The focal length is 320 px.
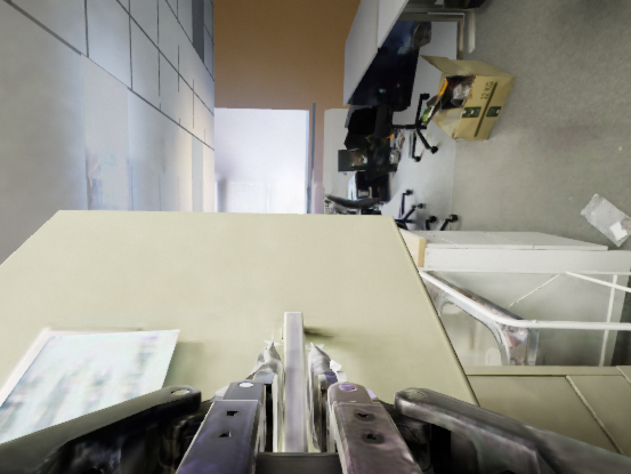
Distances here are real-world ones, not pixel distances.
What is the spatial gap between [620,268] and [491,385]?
140.7 cm

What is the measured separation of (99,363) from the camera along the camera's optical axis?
15.7 cm

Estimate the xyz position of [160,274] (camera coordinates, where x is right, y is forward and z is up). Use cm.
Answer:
(-11.0, 21.8, -2.7)

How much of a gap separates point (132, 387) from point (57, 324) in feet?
0.244

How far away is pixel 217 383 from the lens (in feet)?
0.528

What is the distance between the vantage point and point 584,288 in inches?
57.01

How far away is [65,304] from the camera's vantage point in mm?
191

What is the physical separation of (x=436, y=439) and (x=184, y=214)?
252mm

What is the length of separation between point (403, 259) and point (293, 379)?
144mm

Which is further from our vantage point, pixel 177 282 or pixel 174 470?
pixel 177 282

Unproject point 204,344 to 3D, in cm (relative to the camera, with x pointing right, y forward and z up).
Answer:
(-6.3, 17.8, -6.1)

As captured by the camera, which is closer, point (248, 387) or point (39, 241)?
point (248, 387)

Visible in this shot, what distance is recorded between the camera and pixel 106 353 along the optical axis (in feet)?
0.531

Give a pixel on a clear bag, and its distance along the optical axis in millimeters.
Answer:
(621, 230), 1483 millimeters

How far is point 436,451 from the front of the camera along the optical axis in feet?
0.309

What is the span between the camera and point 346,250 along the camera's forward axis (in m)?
0.255

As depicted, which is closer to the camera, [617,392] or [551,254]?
[617,392]

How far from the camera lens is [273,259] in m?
0.239
